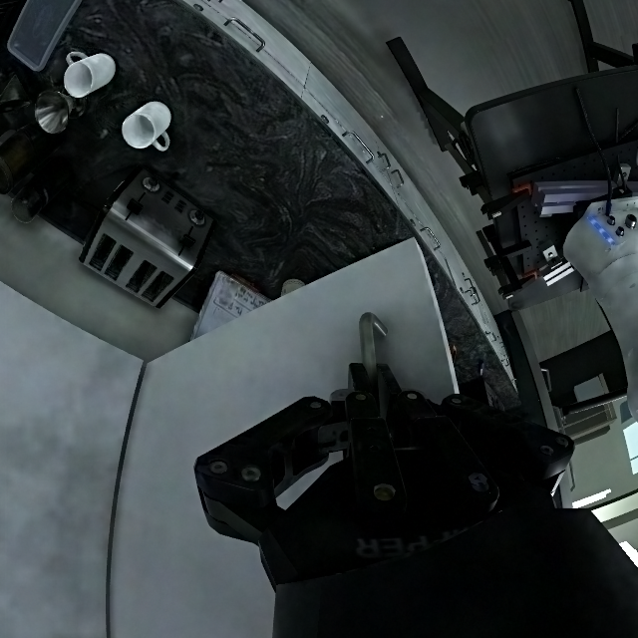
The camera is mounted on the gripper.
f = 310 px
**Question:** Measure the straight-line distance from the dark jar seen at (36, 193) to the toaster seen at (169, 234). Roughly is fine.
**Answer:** 38 cm

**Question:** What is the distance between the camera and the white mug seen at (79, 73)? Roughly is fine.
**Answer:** 35 cm

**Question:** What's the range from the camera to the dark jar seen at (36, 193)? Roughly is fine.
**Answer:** 47 cm

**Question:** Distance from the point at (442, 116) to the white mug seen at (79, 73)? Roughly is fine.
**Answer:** 108 cm

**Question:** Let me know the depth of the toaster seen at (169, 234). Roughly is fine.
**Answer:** 60 cm

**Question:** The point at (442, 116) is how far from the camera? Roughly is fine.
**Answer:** 88 cm

